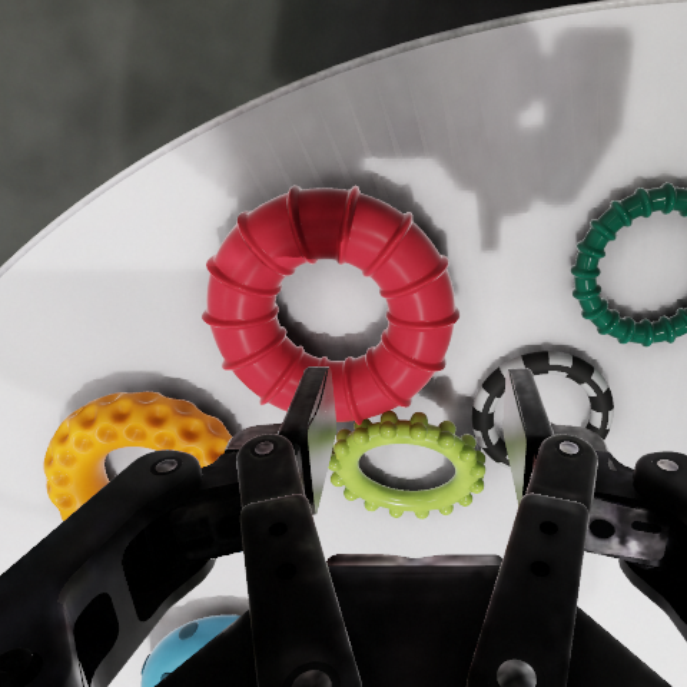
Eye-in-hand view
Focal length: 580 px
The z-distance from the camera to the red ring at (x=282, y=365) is 0.223 meters.
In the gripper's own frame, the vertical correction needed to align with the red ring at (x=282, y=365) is 0.018 meters down.
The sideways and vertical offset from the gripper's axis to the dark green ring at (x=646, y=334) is 0.089 meters right and 0.010 meters down.
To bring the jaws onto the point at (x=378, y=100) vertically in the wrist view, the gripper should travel 0.074 meters up.
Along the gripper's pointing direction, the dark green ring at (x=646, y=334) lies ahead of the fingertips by 0.061 meters.
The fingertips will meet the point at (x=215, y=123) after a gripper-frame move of 0.072 meters left, 0.067 meters up and 0.072 meters forward.
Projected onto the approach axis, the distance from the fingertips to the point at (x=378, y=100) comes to 0.072 meters.
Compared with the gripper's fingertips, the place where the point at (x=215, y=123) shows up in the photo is higher.
